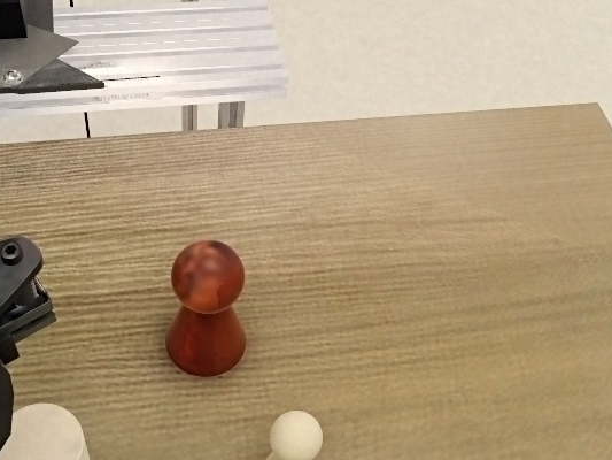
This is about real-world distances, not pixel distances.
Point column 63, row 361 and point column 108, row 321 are 1.1 inches apart.
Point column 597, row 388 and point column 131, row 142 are 11.1 inches apart.
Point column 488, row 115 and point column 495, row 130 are 0.5 inches apart.
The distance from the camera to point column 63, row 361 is 14.8 inches.
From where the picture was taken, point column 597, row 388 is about 15.8 inches away.
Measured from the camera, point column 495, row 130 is 19.8 inches away.
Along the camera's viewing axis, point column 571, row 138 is 20.0 inches out.
